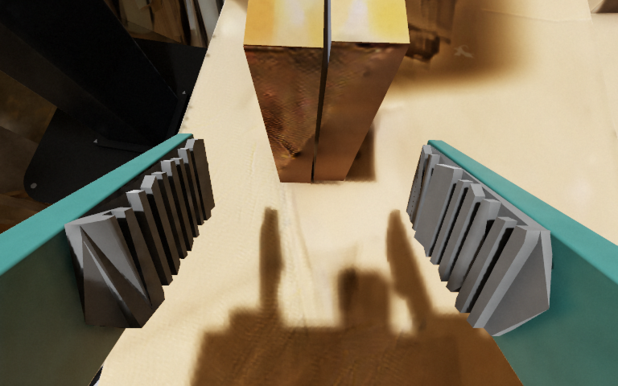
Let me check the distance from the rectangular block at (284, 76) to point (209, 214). 4.6 cm
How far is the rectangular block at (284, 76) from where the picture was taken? 7.0 cm
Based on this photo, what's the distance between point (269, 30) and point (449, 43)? 19.0 cm
